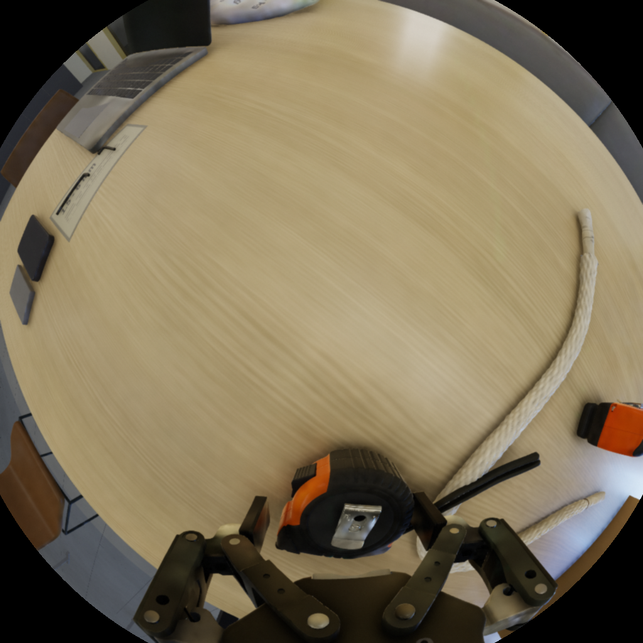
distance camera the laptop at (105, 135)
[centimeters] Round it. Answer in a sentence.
The laptop at (105, 135) has a depth from the camera of 16 centimetres.
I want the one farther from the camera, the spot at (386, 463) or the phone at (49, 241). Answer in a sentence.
Between the spot at (386, 463) and the phone at (49, 241), the object deeper in the scene is the phone at (49, 241).
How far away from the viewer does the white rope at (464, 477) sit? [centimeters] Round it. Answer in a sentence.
Measured from the camera, the white rope at (464, 477) is 12 centimetres away.
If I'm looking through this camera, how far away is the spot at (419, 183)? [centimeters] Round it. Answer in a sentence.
The spot at (419, 183) has a depth from the camera of 15 centimetres.
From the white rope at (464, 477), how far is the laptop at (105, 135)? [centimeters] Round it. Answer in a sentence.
In the real scene, the white rope at (464, 477) and the laptop at (105, 135) are separated by 47 centimetres, point to point.
